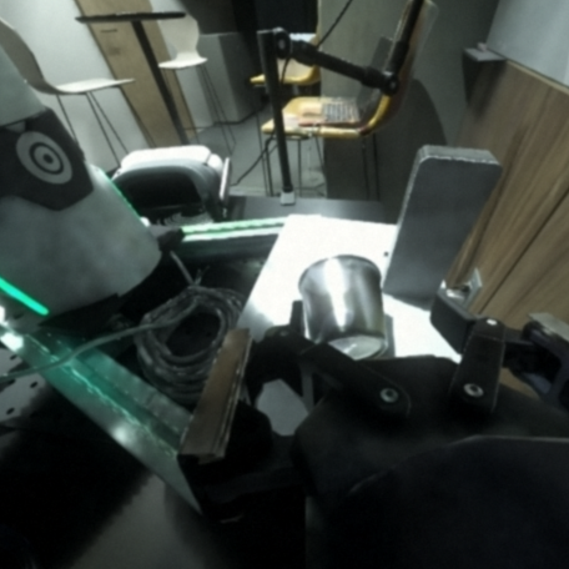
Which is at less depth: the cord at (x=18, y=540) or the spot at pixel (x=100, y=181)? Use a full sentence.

Out of the cord at (x=18, y=540) and the spot at pixel (x=100, y=181), closest to the camera is the cord at (x=18, y=540).

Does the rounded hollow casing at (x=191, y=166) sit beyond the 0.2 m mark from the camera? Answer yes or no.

Yes

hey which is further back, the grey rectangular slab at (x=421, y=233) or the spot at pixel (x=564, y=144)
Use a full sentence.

Measured from the camera, the farther of the grey rectangular slab at (x=421, y=233) and the spot at pixel (x=564, y=144) is the spot at pixel (x=564, y=144).

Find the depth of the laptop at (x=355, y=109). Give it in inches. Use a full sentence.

The laptop at (x=355, y=109) has a depth from the camera of 37.7 in.

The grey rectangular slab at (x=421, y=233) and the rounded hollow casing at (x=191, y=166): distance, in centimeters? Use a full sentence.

The real-world distance between the grey rectangular slab at (x=421, y=233) and the rounded hollow casing at (x=191, y=166) is approximately 40.3 cm.

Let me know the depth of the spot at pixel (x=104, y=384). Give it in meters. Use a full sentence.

From the lens, the spot at pixel (x=104, y=384) is about 0.239 m away.

